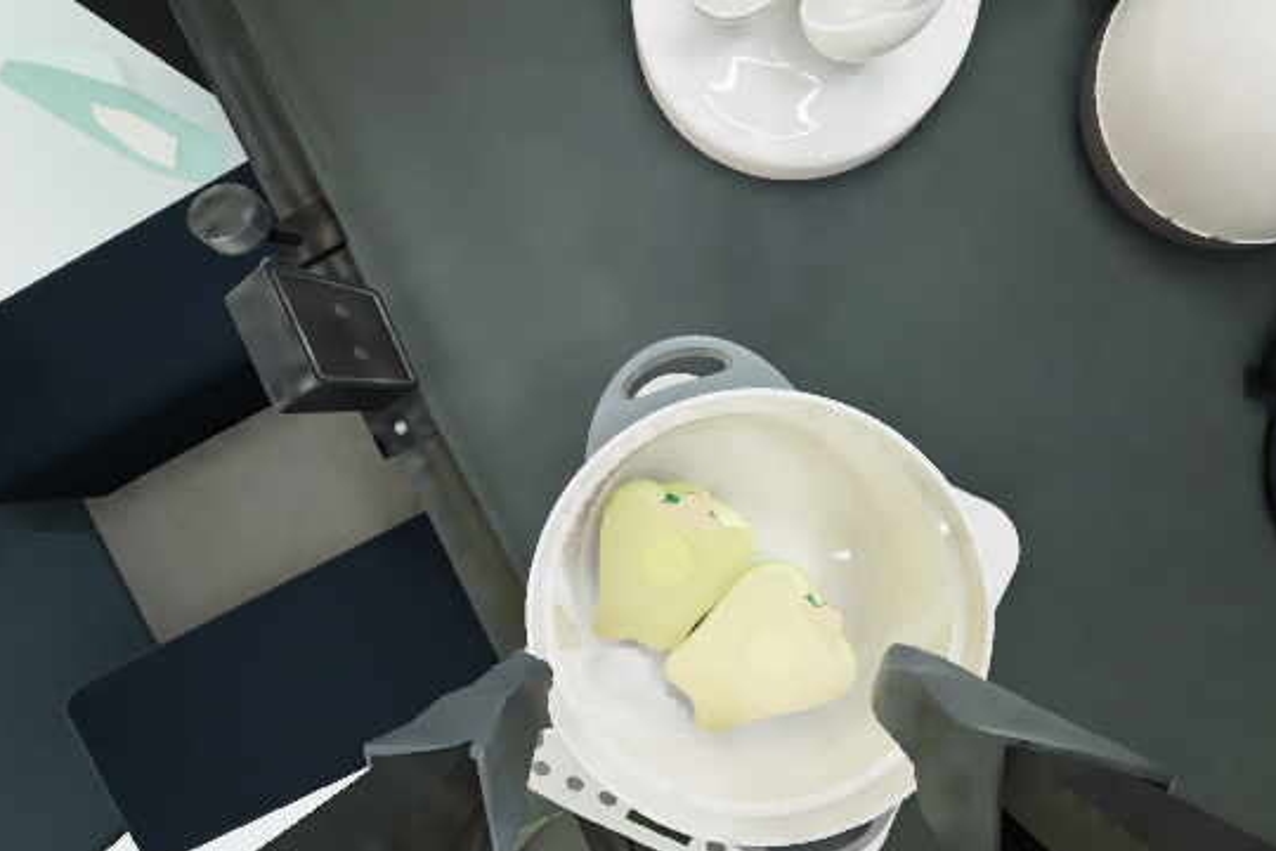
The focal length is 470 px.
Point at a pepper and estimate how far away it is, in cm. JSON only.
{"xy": [681, 535], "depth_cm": 14.7}
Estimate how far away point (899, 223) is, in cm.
20.2
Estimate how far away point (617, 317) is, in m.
0.21
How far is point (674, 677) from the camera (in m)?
0.15
